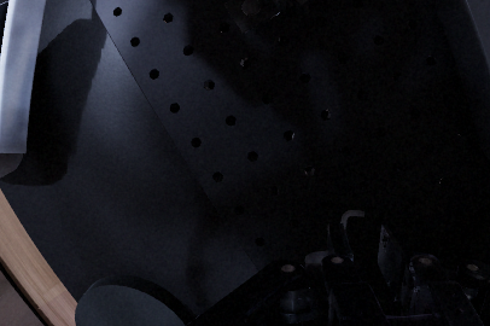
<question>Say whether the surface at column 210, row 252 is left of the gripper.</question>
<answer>Yes.</answer>
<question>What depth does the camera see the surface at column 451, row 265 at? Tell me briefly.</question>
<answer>I'd estimate 0.193m.</answer>
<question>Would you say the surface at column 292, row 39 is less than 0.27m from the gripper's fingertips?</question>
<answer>Yes.</answer>
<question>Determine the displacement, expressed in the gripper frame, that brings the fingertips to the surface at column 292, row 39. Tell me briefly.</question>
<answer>Move 0.035m left, 0.104m up and 0.052m forward.</answer>
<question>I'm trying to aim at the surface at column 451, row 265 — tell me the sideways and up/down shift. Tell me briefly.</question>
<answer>It needs 0.063m right and 0.023m down.</answer>
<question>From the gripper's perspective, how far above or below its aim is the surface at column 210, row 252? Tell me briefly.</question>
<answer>0.038m down relative to the gripper axis.</answer>
